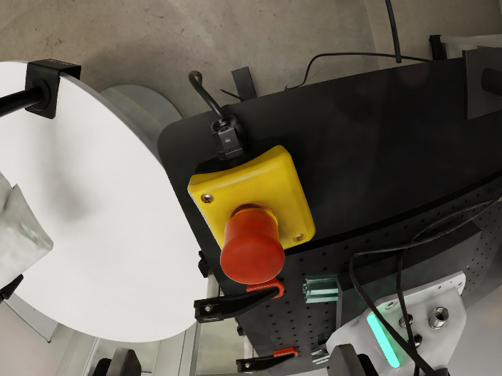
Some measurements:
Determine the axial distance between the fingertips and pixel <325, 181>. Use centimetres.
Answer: 14
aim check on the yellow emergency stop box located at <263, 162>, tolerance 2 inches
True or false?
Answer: false
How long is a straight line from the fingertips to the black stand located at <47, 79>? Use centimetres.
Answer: 43
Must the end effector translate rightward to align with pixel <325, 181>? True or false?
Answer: true
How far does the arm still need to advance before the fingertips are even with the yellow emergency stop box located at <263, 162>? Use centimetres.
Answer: 8
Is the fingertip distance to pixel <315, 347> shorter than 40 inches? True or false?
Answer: true
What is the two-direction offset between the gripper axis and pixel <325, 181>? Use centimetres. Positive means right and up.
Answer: 9, 3
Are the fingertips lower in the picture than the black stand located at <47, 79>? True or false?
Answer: true
